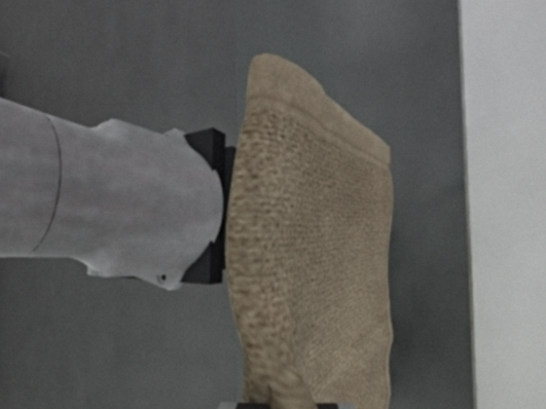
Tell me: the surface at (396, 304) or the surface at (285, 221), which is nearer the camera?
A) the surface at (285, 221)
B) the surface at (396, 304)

A) the surface at (285, 221)

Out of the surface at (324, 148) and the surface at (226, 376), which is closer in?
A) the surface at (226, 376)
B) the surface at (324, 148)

B) the surface at (324, 148)

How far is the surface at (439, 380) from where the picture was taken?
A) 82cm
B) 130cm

A) 82cm

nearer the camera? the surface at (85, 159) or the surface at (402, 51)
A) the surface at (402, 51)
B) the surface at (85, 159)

B) the surface at (85, 159)

